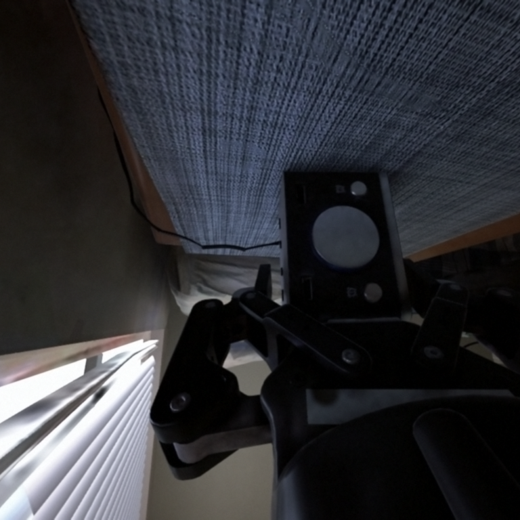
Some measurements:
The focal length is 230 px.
fingertips to the black power cable = 6 inches
L/R offset from the gripper to the surface at (223, 219) = left by 4 inches
finger alignment to the surface at (66, 4) = left by 9 inches and up by 8 inches
distance, fingertips to the surface at (266, 212) = 3 inches
